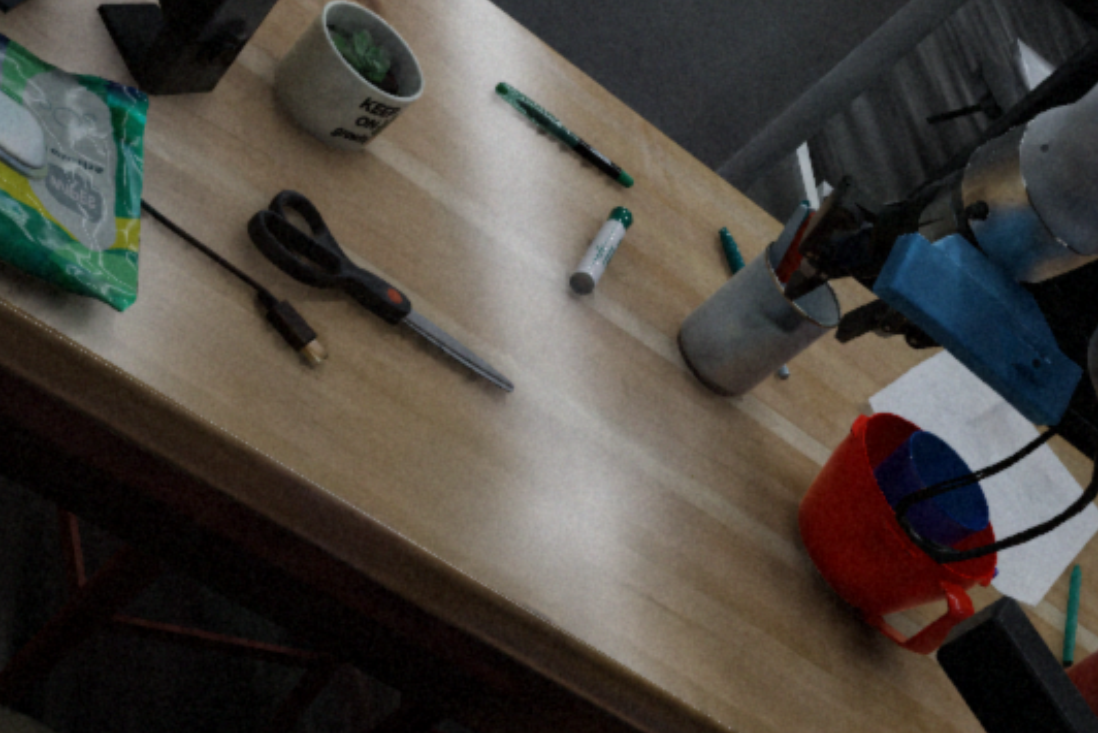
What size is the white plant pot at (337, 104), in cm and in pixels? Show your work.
Real span ≈ 7.7 cm
Edges: (302, 33), (392, 122)
Apparent span = √((392 − 302)² + (122 − 33)²) = 127 px
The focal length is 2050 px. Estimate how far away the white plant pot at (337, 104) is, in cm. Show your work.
Distance = focal length × real span / apparent span = 2050 × 7.7 / 127 = 124.3 cm
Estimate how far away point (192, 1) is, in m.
1.148
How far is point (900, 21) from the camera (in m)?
2.407
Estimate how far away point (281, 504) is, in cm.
109.5
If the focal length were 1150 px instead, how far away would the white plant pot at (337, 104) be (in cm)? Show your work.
Distance = focal length × real span / apparent span = 1150 × 7.7 / 127 = 69.7 cm
